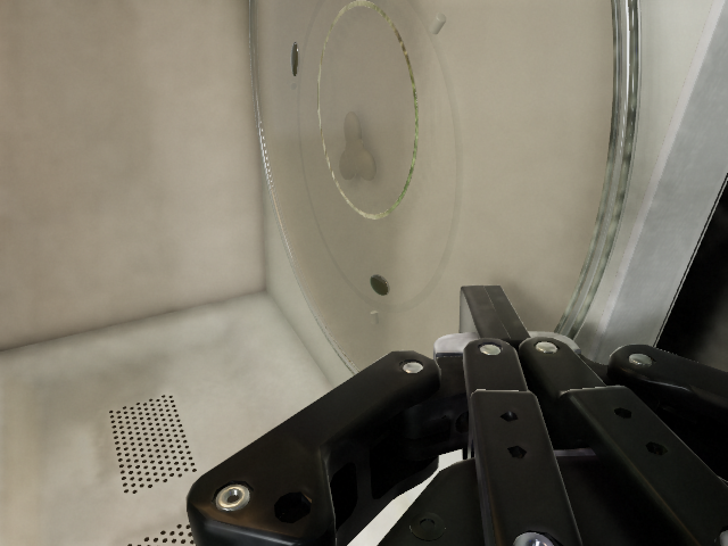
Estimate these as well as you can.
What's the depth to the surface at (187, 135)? approximately 34.0 cm
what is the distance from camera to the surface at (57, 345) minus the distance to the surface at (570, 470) approximately 26.9 cm
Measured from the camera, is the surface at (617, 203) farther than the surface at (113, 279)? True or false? false
